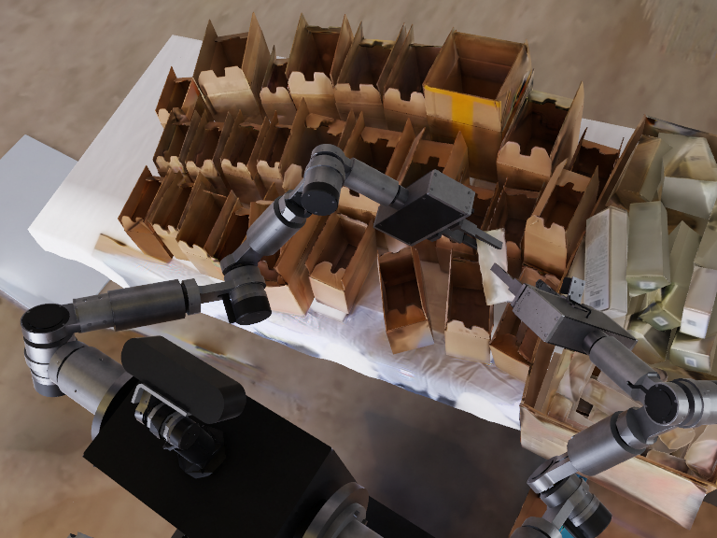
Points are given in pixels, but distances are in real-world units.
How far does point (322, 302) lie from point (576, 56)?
1.664 metres

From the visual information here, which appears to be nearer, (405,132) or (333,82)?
(405,132)

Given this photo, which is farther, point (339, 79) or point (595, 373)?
point (339, 79)

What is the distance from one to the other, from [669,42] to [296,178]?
1.785 m

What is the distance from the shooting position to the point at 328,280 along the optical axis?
5.358 ft

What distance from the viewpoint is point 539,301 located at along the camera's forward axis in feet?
3.216

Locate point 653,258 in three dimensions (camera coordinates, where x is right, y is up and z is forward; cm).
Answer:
(53.8, 2.0, 135.7)

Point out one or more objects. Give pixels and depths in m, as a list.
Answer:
- product box (642, 185): 1.442 m

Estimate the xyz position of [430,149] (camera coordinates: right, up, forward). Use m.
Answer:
(0.167, 0.276, 1.709)

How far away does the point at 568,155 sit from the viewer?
1740 mm

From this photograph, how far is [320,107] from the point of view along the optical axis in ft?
6.281

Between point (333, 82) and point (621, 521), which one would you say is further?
point (333, 82)

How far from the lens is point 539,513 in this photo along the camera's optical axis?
1.799 metres

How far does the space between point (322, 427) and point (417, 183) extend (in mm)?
1306

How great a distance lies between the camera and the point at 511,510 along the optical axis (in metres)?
2.026

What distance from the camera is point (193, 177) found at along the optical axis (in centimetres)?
188.2

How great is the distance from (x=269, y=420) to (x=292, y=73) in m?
1.142

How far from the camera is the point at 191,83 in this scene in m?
1.981
